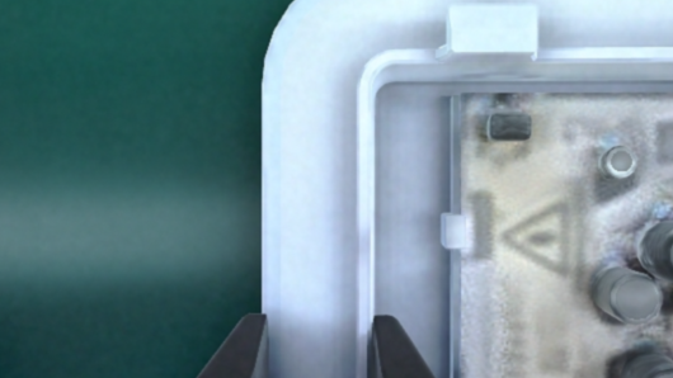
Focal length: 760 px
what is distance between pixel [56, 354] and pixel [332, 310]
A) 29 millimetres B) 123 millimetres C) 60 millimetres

C

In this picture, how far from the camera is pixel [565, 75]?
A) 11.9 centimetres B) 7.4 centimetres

A

